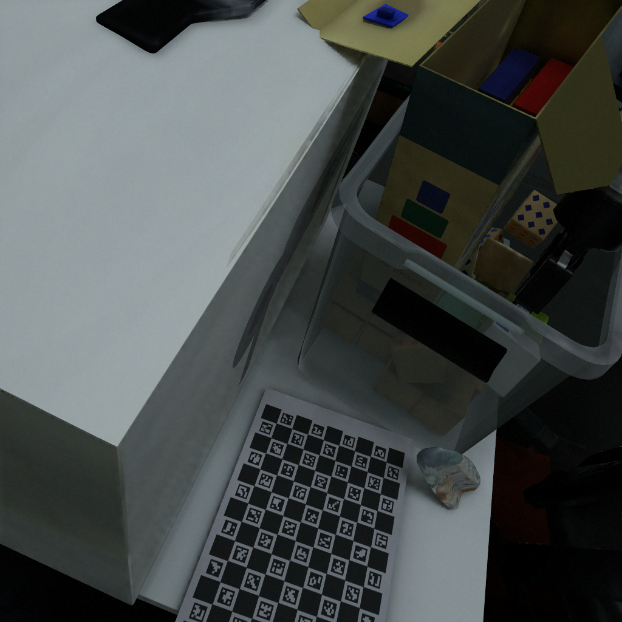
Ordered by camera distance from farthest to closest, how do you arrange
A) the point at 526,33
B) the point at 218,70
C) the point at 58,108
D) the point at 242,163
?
the point at 526,33 > the point at 218,70 > the point at 242,163 > the point at 58,108

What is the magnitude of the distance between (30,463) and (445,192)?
0.335 metres

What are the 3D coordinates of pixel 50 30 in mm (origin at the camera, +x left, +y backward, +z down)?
(134, -263, -145)

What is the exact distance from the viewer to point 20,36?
9.96 inches

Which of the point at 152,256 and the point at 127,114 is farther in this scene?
the point at 127,114

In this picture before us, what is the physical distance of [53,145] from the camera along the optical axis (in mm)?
222

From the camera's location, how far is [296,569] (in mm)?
506

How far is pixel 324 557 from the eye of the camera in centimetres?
51.8

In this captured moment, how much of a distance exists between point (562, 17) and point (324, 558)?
1.866 feet

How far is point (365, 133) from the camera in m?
2.274

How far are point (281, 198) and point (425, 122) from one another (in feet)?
0.503

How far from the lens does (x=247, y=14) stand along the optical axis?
0.344m

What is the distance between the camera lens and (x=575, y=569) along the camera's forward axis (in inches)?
24.69

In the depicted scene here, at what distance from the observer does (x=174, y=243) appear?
22.0 centimetres

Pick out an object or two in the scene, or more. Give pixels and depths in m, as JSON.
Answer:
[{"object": "long blue block", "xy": [511, 82], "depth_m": 0.476}, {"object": "tan cube", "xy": [506, 260], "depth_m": 0.697}]

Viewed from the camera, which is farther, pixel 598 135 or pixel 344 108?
pixel 344 108

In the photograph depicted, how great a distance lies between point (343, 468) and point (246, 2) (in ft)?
1.512

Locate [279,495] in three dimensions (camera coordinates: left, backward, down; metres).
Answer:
(0.034, -0.547, 0.198)
